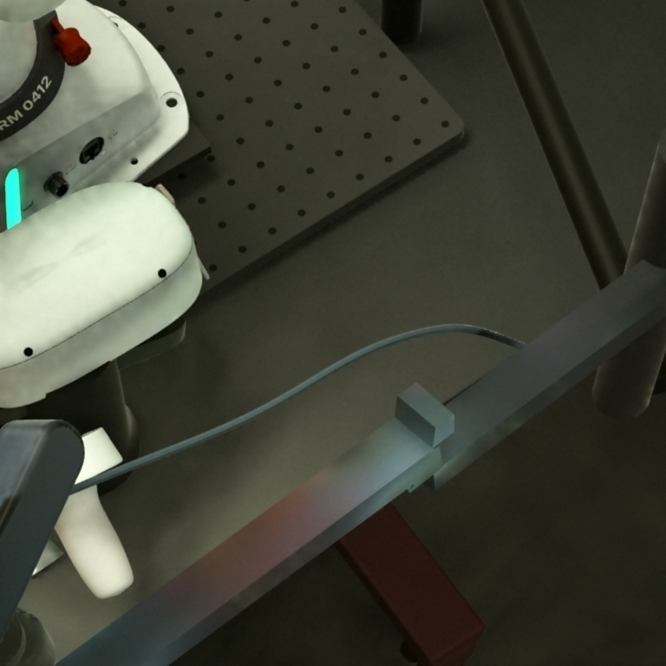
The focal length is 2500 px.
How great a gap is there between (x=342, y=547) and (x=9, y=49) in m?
0.979

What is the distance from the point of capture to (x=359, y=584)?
8.740ft

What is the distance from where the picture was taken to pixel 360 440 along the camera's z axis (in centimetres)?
175.3

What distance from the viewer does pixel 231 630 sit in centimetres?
264.0

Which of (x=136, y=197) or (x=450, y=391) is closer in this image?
(x=136, y=197)

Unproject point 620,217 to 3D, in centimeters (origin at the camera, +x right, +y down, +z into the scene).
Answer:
(21.2, -8.5, 184.0)

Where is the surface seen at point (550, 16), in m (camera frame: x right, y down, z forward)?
(0.167, -0.244, 1.922)

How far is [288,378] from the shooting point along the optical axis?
5.823 feet

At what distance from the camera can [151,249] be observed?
5.172 feet

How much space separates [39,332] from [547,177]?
47.3 centimetres

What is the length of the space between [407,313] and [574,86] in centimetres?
23.5

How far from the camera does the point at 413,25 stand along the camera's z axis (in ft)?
6.162

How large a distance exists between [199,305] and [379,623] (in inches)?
36.04

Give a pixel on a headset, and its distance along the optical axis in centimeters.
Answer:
(114,272), 156.5 centimeters

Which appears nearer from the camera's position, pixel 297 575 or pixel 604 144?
pixel 604 144

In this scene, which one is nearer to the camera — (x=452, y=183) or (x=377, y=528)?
(x=452, y=183)

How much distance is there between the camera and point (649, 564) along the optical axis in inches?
105.31

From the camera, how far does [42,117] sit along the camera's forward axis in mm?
1703
